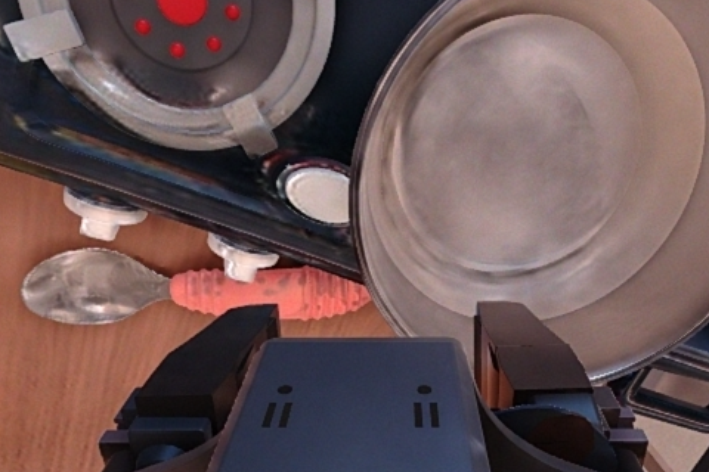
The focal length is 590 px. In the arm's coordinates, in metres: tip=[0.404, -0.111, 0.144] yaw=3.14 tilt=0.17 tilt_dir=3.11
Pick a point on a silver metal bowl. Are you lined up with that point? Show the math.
Silver metal bowl: at (588, 74)
Spot straight below the gripper: (357, 255)
Gap right in the picture: about 0.073 m
Gap up in the picture: about 0.058 m
Picture right, in the arm's axes = (cos(yaw), sin(yaw)) = (cos(3.14), sin(3.14)) = (-1.000, 0.002)
Picture up, in the arm's axes = (-sin(yaw), cos(yaw)) = (-0.002, -1.000)
Move = gap right * picture right + gap up * picture up = 0.073 * (-1.000, 0.002) + 0.058 * (-0.002, -1.000) = (-0.073, -0.058) m
Goal = tip + move = (0.404, -0.111) + (-0.073, -0.058) = (0.331, -0.169) m
Length of the move = sqrt((-0.073)^2 + (-0.058)^2) = 0.093 m
Lined up (within 0.02 m)? 0.093 >= 0.02, so no
